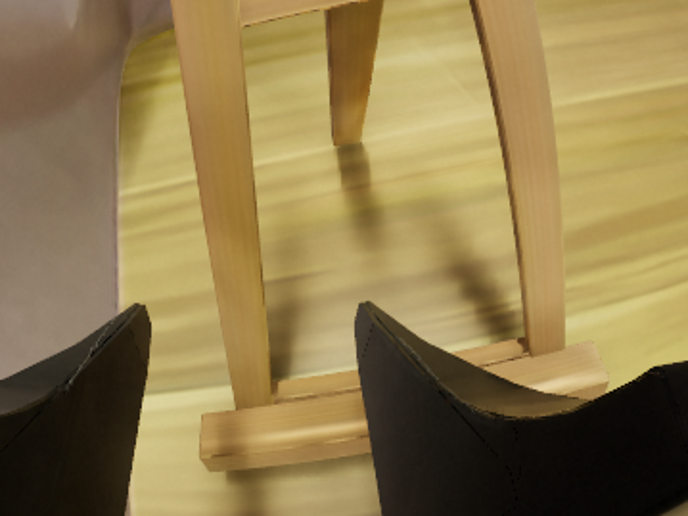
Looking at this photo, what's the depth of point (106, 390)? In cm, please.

10.6 cm.

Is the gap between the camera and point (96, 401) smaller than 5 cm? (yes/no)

No.

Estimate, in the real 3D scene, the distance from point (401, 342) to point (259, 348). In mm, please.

125 mm.

